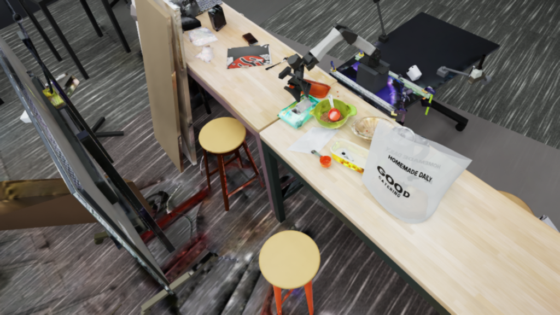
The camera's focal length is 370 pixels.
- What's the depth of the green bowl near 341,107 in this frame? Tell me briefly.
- Somewhere near 2.05 metres.
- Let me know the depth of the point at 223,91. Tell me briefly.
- Maybe 2.29 metres.
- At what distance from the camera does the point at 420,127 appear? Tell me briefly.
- Close to 3.24 metres.
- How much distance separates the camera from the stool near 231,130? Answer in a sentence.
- The stool near 231,130 sits about 2.50 metres away.
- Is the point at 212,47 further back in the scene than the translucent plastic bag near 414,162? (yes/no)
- yes
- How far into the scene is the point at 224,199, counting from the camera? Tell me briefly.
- Somewhere near 2.77 metres.
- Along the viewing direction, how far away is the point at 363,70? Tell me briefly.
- About 2.32 metres.
